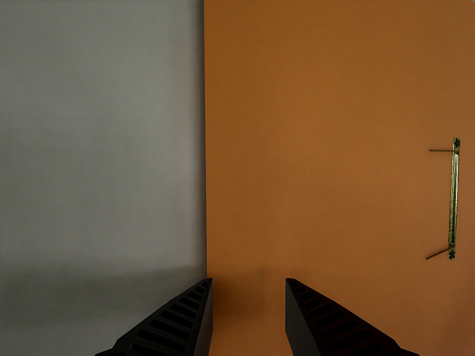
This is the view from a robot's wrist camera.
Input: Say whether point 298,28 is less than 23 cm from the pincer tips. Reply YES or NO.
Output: YES
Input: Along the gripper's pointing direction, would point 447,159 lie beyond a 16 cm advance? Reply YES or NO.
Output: NO
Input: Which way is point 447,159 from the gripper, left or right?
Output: right
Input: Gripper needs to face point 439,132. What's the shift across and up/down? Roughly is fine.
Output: right by 16 cm, then up by 10 cm
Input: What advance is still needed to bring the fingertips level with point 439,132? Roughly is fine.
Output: 6 cm
